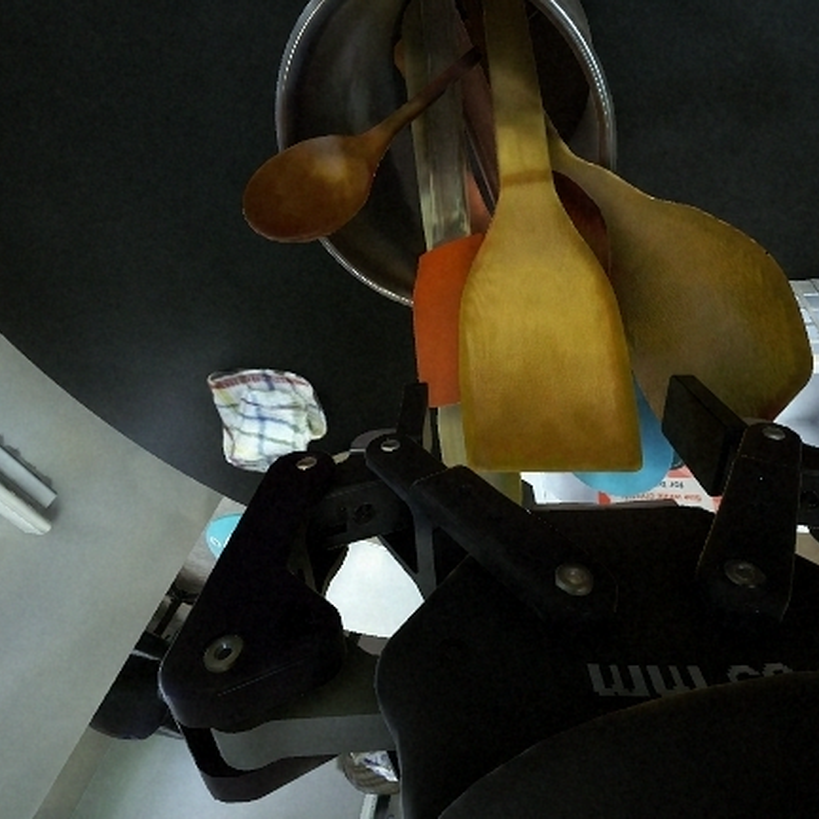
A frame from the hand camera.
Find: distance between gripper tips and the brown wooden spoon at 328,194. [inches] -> 5.3 in
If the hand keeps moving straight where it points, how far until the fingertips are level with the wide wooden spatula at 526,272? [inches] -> 1.4 in
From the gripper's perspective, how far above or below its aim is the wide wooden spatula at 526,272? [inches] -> 1.3 in up
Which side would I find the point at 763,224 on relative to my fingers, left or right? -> Right
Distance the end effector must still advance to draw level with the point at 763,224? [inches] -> 8.6 in
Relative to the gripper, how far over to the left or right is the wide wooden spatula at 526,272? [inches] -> 0.1 in left
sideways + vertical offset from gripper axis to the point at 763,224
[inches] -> 7.7 in right; 1.2 in up
